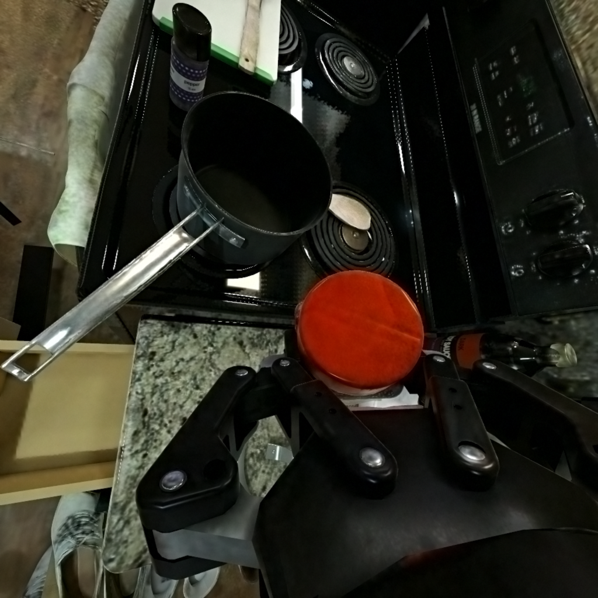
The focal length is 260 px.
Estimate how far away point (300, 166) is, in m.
0.374
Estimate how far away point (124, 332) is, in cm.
54.2
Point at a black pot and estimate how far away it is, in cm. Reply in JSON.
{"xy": [254, 208], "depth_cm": 39.8}
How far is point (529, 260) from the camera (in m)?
0.393
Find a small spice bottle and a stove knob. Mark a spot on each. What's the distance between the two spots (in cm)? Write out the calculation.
Small spice bottle: at (187, 84), depth ≈ 36.2 cm
Stove knob: at (573, 257), depth ≈ 33.8 cm
Gap across the image ≈ 55.8 cm
Depth gap = 36.2 − 33.8 = 2.4 cm
Straight-line distance = √(gap across the image² + depth gap²) = √(55.8² + 2.4²) = 55.9 cm
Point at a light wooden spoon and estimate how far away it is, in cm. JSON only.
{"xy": [348, 205], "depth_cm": 49.0}
